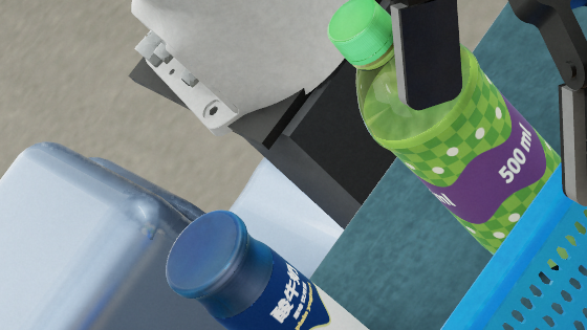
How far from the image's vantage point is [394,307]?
883mm

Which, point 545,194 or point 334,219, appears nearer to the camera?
point 545,194

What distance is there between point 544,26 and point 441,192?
369 millimetres

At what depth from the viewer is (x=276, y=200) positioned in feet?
5.189

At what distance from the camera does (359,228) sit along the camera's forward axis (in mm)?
941

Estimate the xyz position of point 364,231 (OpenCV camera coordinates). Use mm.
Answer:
(45, 42, 937)

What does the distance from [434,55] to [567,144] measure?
89mm

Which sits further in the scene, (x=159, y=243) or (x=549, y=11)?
(x=159, y=243)

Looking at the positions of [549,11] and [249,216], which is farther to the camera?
[249,216]

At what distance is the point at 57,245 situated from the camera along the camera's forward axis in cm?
108.2

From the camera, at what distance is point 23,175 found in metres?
1.166

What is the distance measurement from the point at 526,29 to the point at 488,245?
195 mm

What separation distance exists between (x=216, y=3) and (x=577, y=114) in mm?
612

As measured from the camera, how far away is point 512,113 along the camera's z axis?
2.530ft

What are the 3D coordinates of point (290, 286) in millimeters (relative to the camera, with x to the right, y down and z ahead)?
(-1, 62, 753)

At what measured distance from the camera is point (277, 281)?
745mm

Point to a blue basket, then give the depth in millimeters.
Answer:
(471,313), 701 millimeters

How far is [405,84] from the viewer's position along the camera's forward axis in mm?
501
